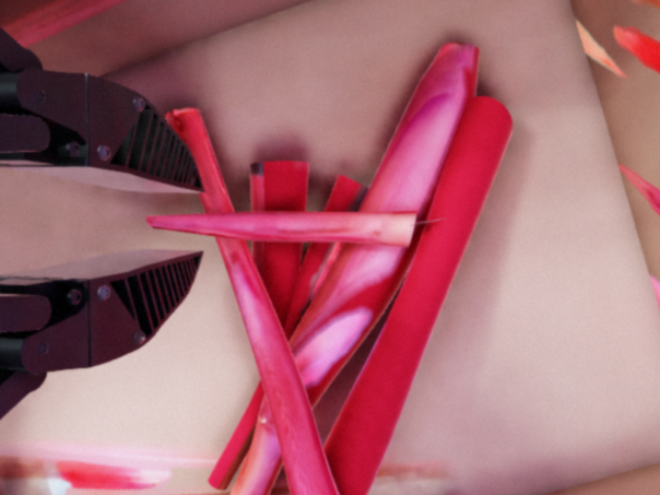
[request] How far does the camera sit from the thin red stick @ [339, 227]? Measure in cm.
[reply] 17.6 cm
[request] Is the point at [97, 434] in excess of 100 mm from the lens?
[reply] yes
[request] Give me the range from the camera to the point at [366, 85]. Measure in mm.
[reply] 202 mm
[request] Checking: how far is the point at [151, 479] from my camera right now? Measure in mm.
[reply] 222 mm
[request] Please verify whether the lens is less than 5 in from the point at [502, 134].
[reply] no
